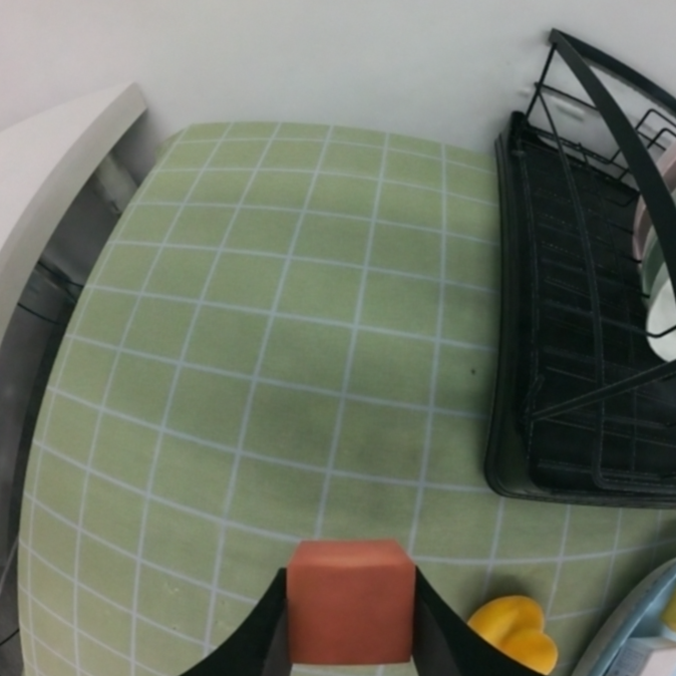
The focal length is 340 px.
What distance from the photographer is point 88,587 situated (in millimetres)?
129

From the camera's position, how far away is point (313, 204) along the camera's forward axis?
0.724 feet

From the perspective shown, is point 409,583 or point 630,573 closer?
point 409,583

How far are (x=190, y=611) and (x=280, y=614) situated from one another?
119 millimetres

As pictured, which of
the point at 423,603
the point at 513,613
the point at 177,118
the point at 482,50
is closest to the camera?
the point at 423,603

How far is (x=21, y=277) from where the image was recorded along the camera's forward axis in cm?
19.3

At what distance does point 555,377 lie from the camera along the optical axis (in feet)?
0.538

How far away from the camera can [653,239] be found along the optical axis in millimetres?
124

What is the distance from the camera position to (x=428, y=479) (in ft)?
0.518

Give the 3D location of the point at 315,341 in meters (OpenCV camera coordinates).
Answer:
(-0.012, 0.002, 0.185)

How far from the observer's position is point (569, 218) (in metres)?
0.209

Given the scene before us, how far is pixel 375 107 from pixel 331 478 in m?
0.303

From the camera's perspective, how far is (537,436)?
0.502 feet

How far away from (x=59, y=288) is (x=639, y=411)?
107.9 cm

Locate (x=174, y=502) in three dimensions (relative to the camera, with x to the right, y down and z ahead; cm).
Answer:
(-8.8, 8.7, 15.3)

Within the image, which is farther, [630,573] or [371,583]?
[630,573]

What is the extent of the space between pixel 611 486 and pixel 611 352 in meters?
0.125
